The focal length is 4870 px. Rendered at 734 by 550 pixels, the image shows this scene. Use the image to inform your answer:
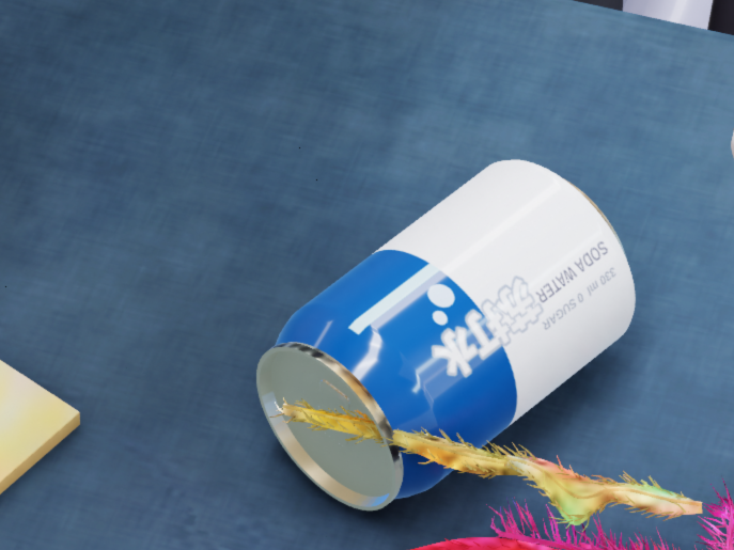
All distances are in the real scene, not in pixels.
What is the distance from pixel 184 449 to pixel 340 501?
0.176 feet

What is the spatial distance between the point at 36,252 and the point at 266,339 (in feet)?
0.266

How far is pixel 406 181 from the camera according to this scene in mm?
1550

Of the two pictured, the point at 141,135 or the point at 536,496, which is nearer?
the point at 536,496

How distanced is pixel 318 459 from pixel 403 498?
2.8 cm

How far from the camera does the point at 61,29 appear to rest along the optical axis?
1.595m

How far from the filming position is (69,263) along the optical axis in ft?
5.002

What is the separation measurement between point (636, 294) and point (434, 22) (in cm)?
13.5

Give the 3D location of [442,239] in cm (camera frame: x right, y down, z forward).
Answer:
(2.3, -1.0, 144.4)

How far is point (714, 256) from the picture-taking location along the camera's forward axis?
1.529 m

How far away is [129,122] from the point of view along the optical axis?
156.7cm

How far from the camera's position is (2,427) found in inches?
57.88

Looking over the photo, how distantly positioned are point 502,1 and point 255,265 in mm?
143

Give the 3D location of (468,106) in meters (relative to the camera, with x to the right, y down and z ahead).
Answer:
(0.033, -0.055, 1.573)

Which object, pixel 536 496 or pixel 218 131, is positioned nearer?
pixel 536 496

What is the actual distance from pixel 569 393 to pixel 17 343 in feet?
0.561

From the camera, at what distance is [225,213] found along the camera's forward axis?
154.0 centimetres

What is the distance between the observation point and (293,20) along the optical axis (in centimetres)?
159.9

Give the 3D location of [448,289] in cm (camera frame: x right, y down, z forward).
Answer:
(2.4, 0.4, 143.0)

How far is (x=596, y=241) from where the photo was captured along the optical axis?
57.21 inches
